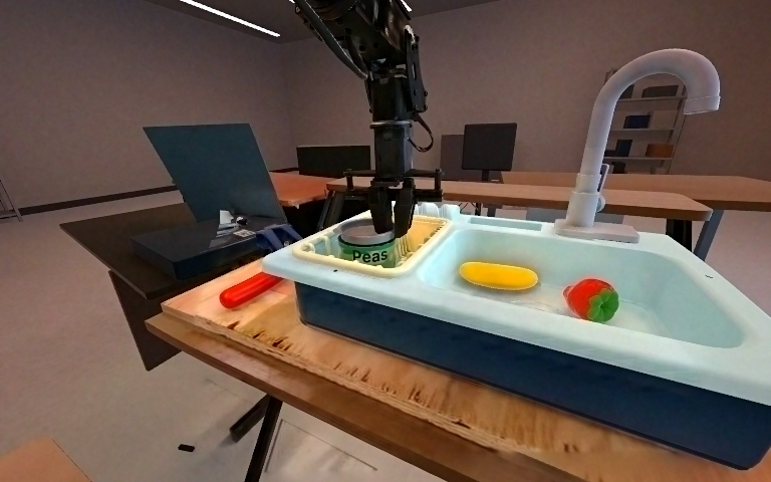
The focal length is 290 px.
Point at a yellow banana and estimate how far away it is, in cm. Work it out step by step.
Position in the image: (476, 274)
Edges: (460, 271), (536, 281)
Size in the image = sqrt((536 - 460)^2 + (281 - 271)^2) = 77 px
Actual size: about 8.6 cm
Depth = focal length * actual size / size in the image = 290 * 8.6 / 77 = 32.4 cm
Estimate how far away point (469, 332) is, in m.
0.224
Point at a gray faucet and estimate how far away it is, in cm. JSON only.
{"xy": [581, 206], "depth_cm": 34.0}
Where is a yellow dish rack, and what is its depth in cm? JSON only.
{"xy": [422, 234], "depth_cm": 38.8}
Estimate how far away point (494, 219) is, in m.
0.413
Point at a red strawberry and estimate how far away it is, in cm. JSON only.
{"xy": [590, 299], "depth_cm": 26.4}
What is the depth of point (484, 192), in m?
0.535
